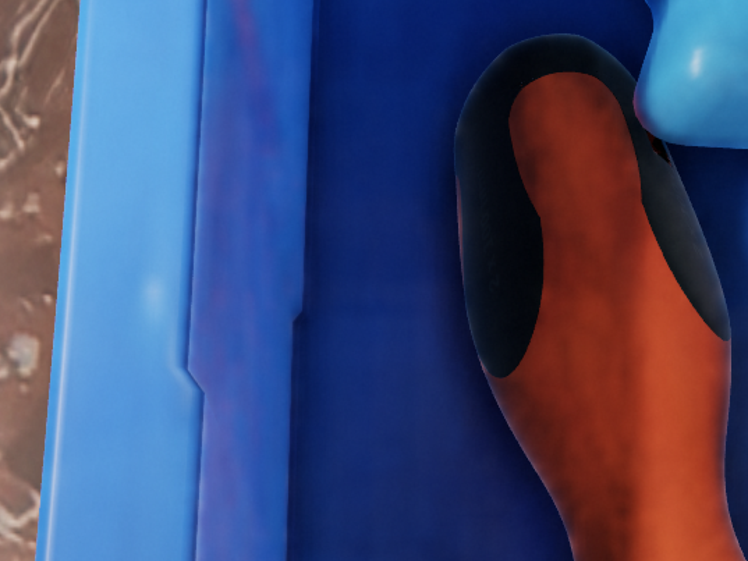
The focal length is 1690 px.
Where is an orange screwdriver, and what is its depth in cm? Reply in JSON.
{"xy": [616, 345], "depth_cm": 19.0}
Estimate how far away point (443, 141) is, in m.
0.234
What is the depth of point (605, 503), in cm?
18.6
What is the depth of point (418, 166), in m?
0.233
